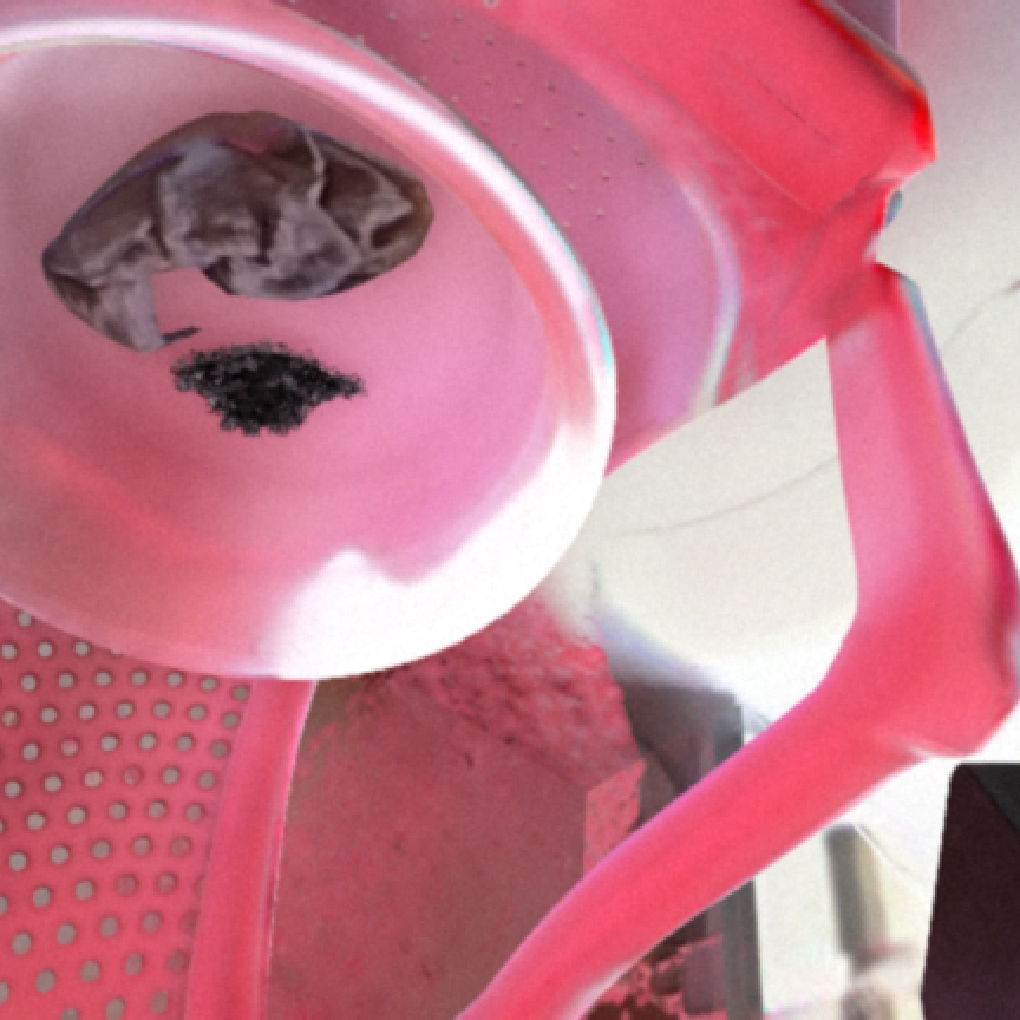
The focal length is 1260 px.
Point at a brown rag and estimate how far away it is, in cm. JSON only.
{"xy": [275, 208], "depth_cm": 52.0}
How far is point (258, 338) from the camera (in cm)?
60.0
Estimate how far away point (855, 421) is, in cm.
48.1
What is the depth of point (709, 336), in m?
0.55
